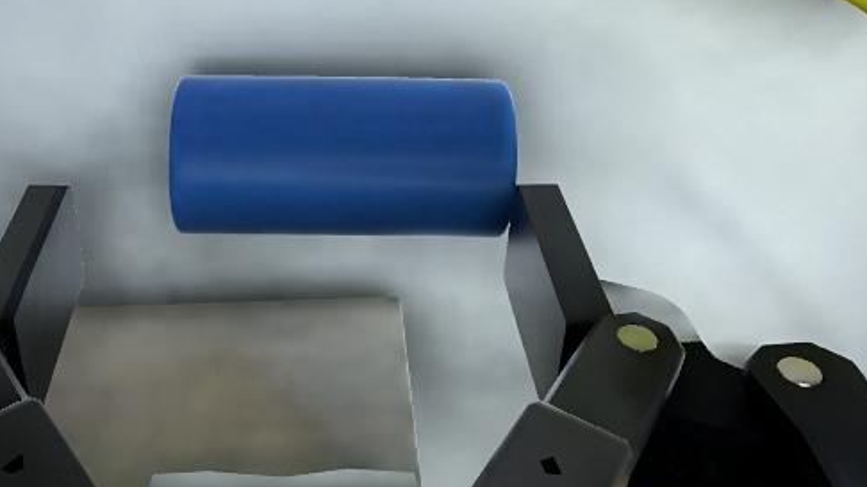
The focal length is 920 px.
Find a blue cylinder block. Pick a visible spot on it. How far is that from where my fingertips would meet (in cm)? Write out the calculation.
Where the fingertips would meet: pixel (294, 198), depth ≈ 17.4 cm
Blue cylinder block: pixel (220, 150), depth ≈ 16.1 cm
Ahead = object depth - fingertip depth = 16.1 - 17.4 = -1.3 cm
Right of the fingertips ≈ -1.3 cm
Down from the fingertips ≈ -0.9 cm
Straight-line distance = √(ahead² + right² + down²) = √((-1.3)² + (-1.3)² + (-0.9)²) = 2.0 cm
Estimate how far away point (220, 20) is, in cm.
17.8
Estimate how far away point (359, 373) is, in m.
0.190
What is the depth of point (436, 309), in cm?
21.3
